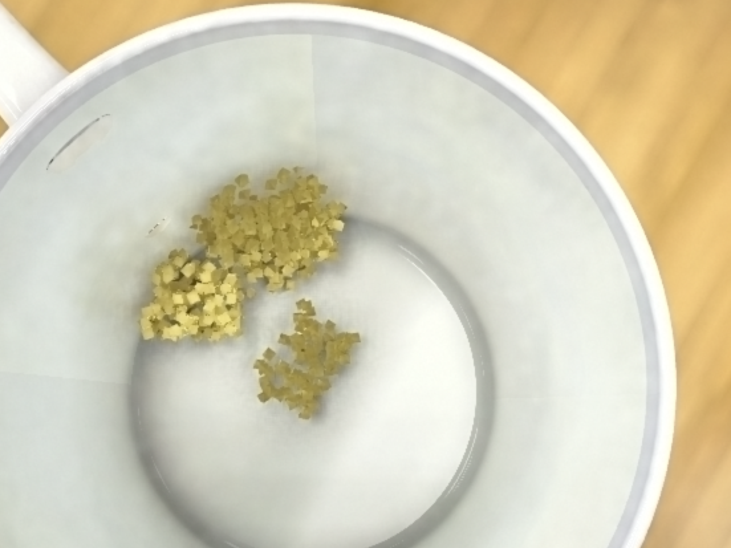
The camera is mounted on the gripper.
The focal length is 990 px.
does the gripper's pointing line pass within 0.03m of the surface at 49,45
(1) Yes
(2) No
(2)

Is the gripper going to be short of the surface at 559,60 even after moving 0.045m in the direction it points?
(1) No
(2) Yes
(2)

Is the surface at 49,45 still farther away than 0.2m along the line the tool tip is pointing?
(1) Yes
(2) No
(2)

